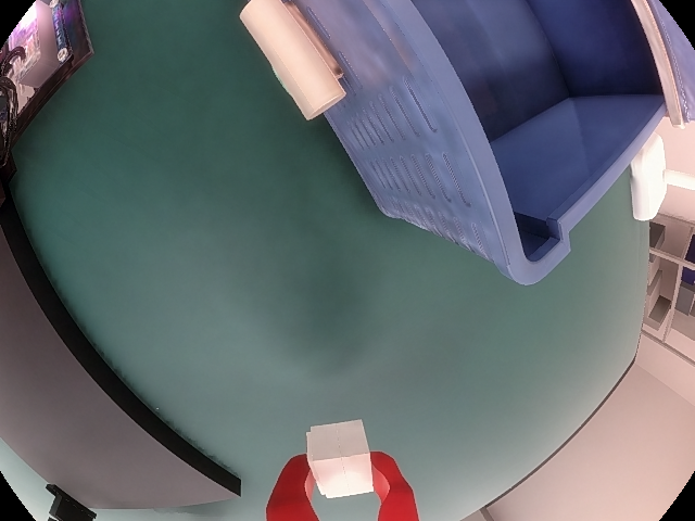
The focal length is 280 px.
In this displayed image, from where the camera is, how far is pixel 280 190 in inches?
3.96

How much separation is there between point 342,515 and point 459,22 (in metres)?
0.37

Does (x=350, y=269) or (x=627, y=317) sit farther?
(x=627, y=317)

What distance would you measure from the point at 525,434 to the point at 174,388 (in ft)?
1.06

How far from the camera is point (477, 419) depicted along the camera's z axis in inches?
6.96

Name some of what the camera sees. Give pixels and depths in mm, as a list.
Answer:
- white block (343,448): 78 mm

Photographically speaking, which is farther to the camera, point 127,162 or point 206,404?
point 206,404

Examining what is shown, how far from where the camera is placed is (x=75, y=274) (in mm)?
87

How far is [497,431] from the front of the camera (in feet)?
0.64

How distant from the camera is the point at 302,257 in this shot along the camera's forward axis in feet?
0.36

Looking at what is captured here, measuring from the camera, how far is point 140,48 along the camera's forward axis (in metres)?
0.07

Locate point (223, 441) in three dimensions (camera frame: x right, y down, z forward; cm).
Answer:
(-7.5, 10.8, 13.2)

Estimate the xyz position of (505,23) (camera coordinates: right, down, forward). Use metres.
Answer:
(0.076, -0.114, 0.085)

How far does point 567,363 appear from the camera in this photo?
192 mm

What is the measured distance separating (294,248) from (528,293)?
5.49 inches

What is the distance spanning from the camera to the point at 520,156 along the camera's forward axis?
0.242ft

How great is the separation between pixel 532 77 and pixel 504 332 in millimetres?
146
